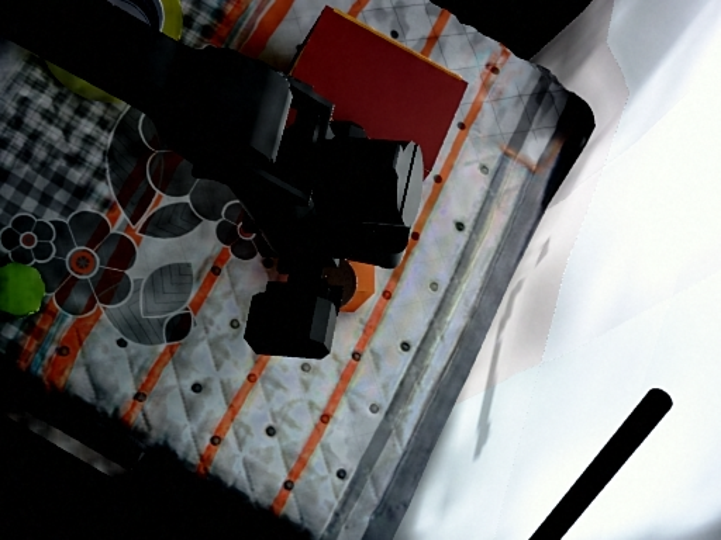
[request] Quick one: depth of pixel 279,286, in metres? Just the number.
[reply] 1.10
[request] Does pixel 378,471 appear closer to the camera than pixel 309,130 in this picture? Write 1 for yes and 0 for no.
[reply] 0
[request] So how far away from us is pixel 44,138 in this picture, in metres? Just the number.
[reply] 1.22
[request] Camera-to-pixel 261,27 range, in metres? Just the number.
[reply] 1.33
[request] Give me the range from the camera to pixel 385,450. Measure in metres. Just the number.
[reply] 1.23
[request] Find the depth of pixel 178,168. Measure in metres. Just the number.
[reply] 1.25
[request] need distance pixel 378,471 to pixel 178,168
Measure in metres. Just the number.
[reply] 0.31
